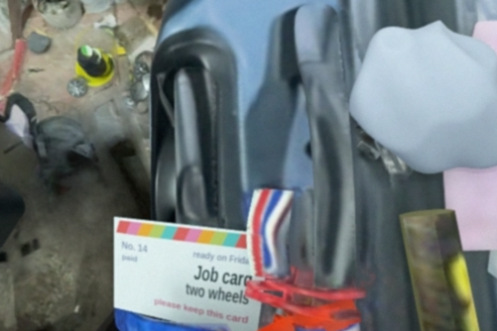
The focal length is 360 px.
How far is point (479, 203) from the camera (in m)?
0.199
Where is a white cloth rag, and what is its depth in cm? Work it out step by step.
Pixel: (443, 110)
Opposite edges: (420, 27), (438, 172)
Apparent span = √((438 - 420)² + (172 - 27)²) = 146 px
True span ≈ 7.5 cm
Distance from the camera = focal length × true span / apparent span = 360 × 7.5 / 146 = 18.5 cm
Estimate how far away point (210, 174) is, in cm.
21.3
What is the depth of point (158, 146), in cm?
26.8
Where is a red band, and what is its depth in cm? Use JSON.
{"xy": [291, 307], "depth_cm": 17.8}
